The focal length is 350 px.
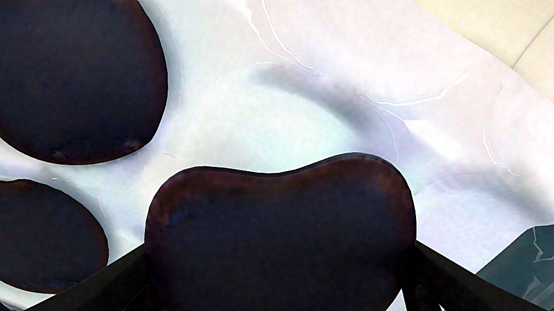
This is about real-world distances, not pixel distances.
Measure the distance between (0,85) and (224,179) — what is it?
0.360ft

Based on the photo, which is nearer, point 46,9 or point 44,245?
point 46,9

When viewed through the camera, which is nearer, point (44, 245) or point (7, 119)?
point (7, 119)

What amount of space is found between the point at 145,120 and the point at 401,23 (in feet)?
0.359

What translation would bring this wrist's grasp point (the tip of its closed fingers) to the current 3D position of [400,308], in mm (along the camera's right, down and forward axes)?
(66, 52, 77)

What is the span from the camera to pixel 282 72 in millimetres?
137

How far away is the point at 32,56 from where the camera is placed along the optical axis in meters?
0.130

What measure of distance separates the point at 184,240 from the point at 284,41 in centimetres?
8.0

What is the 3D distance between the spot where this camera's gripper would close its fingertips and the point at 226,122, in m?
0.064

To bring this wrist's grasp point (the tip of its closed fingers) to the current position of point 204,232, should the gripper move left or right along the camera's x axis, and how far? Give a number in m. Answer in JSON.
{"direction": "left", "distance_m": 0.021}

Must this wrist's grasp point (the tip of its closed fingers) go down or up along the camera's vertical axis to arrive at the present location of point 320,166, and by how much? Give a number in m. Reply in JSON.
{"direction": "up", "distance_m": 0.029}

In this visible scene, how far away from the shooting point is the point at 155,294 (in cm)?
10.5

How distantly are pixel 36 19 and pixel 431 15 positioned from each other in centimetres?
14.5

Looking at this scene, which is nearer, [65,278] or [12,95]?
[12,95]

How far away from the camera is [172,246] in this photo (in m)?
0.096

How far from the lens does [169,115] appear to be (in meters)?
0.145

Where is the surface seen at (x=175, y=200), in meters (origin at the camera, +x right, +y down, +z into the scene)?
(-0.026, 0.012, 0.092)

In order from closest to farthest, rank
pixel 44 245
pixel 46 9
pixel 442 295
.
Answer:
pixel 442 295, pixel 46 9, pixel 44 245

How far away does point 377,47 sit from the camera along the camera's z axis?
14.0 centimetres

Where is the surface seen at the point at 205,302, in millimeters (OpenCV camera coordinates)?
(-21, 44, 104)

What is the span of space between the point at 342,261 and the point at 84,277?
15.5cm

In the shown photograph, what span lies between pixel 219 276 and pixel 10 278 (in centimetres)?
16.1

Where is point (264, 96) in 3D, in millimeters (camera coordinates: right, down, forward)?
(-5, -24, 146)

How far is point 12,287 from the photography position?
197mm

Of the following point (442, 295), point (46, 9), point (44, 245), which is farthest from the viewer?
point (44, 245)

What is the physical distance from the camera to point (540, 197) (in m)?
0.158

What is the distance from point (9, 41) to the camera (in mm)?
129
